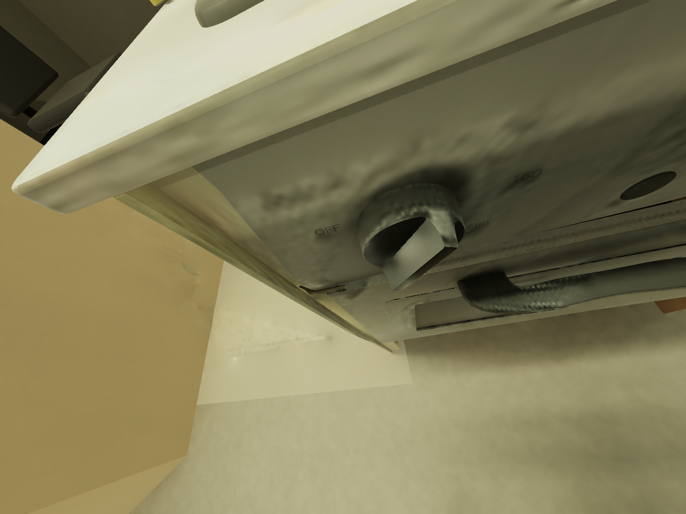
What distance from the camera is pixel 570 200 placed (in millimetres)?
92

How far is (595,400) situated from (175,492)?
1.097m

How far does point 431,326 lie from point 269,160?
335mm

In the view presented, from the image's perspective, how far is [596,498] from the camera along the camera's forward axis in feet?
1.375

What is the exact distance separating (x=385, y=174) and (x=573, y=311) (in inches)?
17.13

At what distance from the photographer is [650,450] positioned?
425mm

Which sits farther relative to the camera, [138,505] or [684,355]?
[138,505]

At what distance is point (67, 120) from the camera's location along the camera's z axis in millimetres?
68

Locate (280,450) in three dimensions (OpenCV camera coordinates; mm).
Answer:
(-171, 528, 608)

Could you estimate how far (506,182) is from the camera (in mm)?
79

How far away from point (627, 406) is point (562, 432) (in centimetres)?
13.7

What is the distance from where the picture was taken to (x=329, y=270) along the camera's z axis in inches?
5.08

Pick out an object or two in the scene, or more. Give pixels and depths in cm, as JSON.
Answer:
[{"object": "gray stove knob", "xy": [419, 217], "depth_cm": 7.0}]

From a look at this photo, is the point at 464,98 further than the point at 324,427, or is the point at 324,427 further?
the point at 324,427

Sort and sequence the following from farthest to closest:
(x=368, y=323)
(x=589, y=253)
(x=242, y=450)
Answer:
(x=242, y=450), (x=368, y=323), (x=589, y=253)

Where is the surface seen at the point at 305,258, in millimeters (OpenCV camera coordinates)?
(-19, 1, 114)

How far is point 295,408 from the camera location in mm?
642

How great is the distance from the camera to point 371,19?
3.5cm
